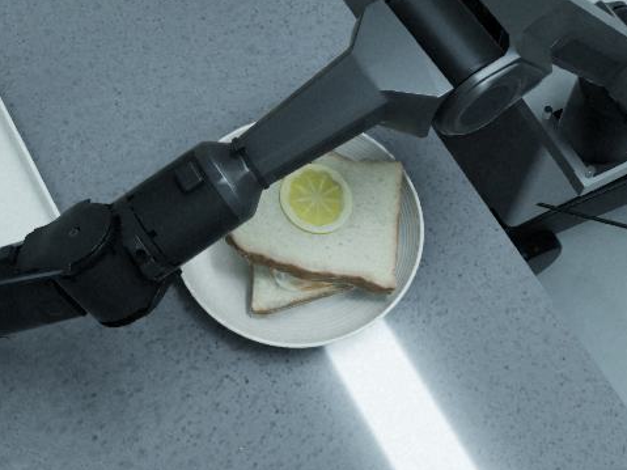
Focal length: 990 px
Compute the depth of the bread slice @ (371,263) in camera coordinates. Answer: 743 millimeters.
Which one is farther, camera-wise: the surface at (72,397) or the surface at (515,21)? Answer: The surface at (72,397).
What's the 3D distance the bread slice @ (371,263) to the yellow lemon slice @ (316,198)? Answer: 64 millimeters.
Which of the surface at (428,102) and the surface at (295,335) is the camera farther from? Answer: The surface at (295,335).
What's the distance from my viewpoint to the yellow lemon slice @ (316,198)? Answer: 748 millimeters.
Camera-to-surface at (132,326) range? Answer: 768 millimeters.
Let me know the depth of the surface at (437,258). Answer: 798 millimeters.
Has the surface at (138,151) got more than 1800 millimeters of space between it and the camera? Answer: Nope.
